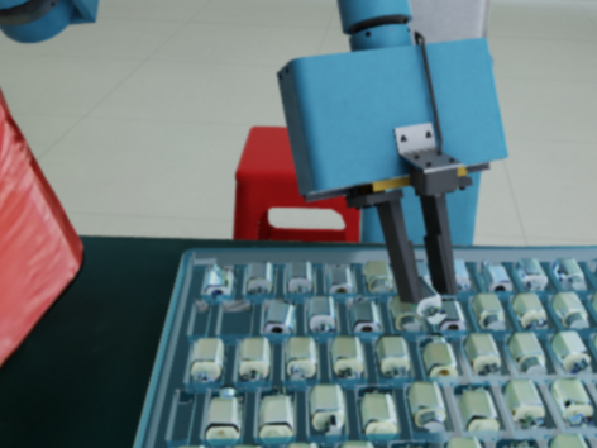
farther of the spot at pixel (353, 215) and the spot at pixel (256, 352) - the spot at pixel (353, 215)
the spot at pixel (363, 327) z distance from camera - 53.8 cm
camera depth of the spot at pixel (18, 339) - 42.9 cm
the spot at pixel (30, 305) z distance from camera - 44.7 cm
